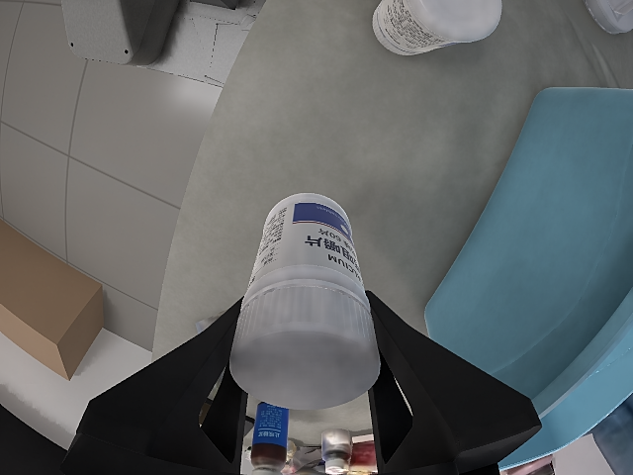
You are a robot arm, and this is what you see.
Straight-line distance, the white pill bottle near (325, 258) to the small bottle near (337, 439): 44 cm.
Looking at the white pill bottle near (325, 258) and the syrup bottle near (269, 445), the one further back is the syrup bottle.
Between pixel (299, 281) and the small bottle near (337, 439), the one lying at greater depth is the small bottle near (337, 439).
